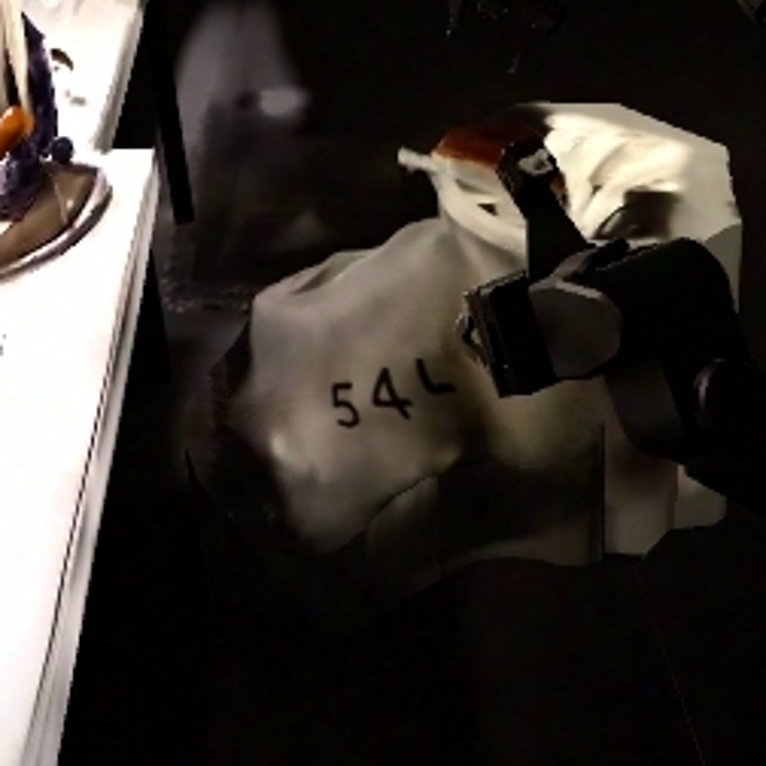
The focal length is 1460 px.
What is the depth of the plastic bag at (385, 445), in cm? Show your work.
True span ≈ 51.8 cm
Endpoints: (325, 259), (431, 584)
Apparent span = √((431 − 325)² + (584 − 259)²) = 342 px
Distance = focal length × true span ÷ apparent span = 1460 × 51.8 ÷ 342 = 221.1 cm
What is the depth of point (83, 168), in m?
1.64
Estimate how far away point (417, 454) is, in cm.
212.7
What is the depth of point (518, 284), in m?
0.84
